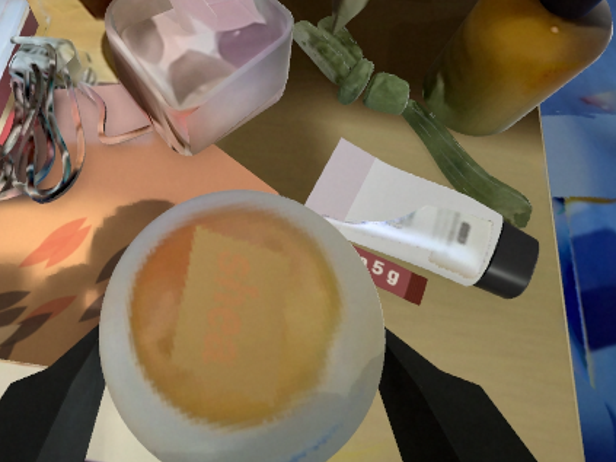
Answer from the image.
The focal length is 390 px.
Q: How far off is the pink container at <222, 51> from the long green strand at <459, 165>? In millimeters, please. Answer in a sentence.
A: Measured in 3D, the distance from the long green strand at <459, 165> to the pink container at <222, 51> is 167 millimeters.
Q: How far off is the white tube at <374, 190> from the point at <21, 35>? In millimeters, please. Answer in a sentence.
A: Measured in 3D, the distance from the point at <21, 35> to the white tube at <374, 190> is 265 millimeters.
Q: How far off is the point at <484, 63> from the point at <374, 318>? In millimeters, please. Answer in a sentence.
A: Measured in 3D, the distance from the point at <374, 318> to the point at <484, 63> is 194 millimeters.
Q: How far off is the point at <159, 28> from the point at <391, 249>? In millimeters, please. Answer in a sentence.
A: Measured in 3D, the distance from the point at <391, 249> to the point at <159, 28> is 198 millimeters.
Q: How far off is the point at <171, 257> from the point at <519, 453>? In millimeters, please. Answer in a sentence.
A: Measured in 3D, the distance from the point at <519, 453> to the point at <171, 257> is 76 millimeters.
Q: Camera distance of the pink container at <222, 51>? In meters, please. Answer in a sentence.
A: The camera is separated from the pink container at <222, 51> by 0.231 meters.
